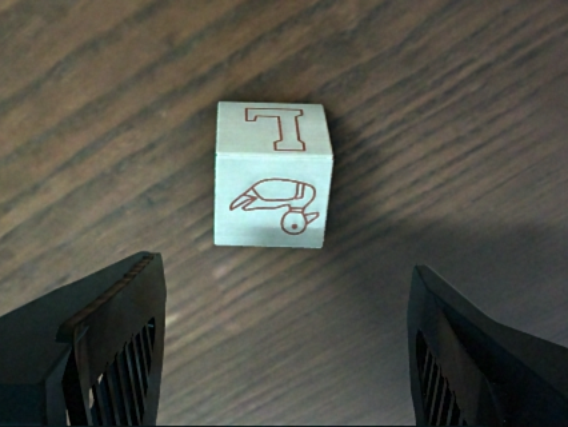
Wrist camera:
1. Say the depth of the block at pixel (260, 168). Measure in millimetres. Number only.
190
2. Does the block at pixel (260, 168) surpass 70mm in width? Write 1 for yes and 0 for no.
0
